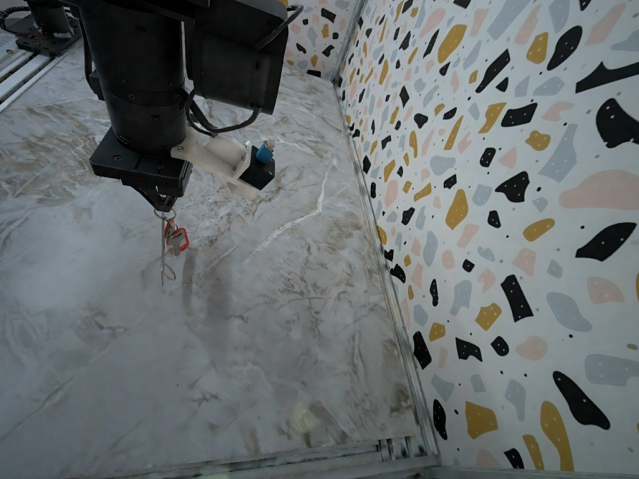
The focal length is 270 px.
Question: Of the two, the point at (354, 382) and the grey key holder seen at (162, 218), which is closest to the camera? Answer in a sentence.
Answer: Comparing the point at (354, 382) and the grey key holder seen at (162, 218), the smaller distance from the camera belongs to the grey key holder seen at (162, 218).

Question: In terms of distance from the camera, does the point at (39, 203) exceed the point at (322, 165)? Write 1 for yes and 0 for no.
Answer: 0

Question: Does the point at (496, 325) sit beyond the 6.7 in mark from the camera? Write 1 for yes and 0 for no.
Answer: 1

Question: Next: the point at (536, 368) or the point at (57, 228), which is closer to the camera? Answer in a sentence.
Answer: Depth-wise, of the point at (536, 368) and the point at (57, 228), the nearer is the point at (536, 368).

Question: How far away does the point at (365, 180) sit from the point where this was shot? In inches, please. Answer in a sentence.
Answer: The point at (365, 180) has a depth from the camera of 29.8 in.

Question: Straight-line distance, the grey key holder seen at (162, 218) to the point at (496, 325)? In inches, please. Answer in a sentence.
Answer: The estimated distance from the point at (496, 325) to the grey key holder seen at (162, 218) is 17.3 in.

